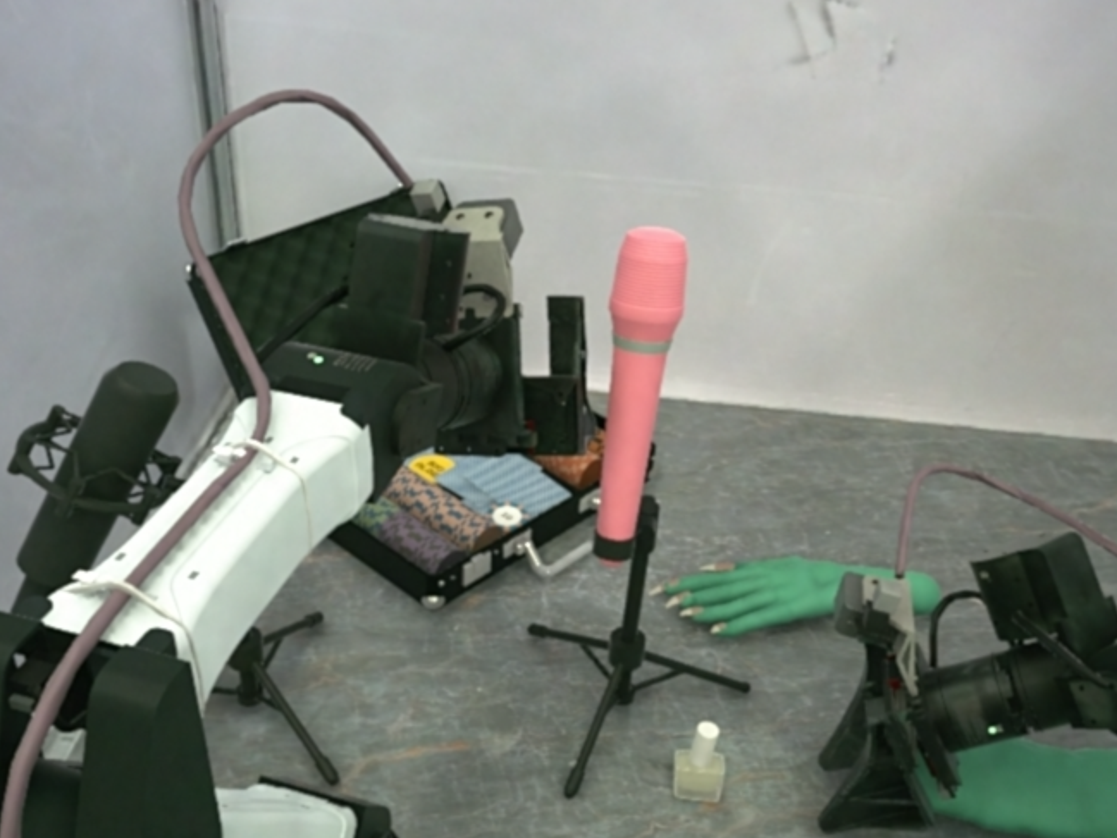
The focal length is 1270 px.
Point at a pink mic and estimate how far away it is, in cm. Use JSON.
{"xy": [634, 367], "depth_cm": 79.5}
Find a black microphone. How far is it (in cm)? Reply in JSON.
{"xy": [131, 396], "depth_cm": 79.4}
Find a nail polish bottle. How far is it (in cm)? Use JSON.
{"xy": [697, 785], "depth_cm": 92.7}
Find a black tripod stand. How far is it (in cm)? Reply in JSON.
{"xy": [630, 658], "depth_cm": 96.4}
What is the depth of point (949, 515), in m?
1.247
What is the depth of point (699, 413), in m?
1.378
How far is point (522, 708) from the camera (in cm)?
100.6
